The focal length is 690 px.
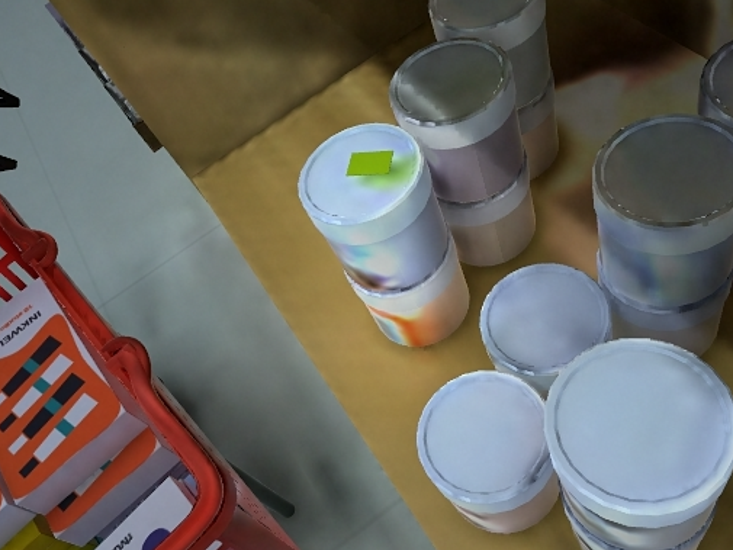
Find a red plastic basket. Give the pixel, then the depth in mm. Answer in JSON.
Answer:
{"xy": [218, 491], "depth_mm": 403}

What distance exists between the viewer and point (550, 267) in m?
0.287

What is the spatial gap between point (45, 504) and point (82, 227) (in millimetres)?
1308

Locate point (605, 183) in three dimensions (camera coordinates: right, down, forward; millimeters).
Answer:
(84, -32, 238)

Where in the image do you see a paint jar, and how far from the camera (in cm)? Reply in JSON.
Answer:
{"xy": [508, 466], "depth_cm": 24.8}

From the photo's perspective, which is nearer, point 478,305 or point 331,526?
point 478,305

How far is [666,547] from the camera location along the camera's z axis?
212 mm

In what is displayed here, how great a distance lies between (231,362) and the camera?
1397mm

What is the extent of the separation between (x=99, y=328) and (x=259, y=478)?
2.595 feet

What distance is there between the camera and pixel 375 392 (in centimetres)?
34.2

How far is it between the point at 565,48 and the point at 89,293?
1.437 meters

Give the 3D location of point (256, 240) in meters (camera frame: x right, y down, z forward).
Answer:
(-0.067, -0.021, 0.425)

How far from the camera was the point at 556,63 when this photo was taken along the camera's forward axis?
43.0 centimetres

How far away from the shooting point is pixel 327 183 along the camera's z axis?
27.9 cm

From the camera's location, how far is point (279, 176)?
450mm

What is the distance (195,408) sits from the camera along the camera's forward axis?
136.3 cm

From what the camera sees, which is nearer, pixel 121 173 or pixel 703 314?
pixel 703 314

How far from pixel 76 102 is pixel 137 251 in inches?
27.78

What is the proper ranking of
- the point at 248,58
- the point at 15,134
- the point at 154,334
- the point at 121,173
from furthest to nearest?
the point at 15,134, the point at 121,173, the point at 154,334, the point at 248,58
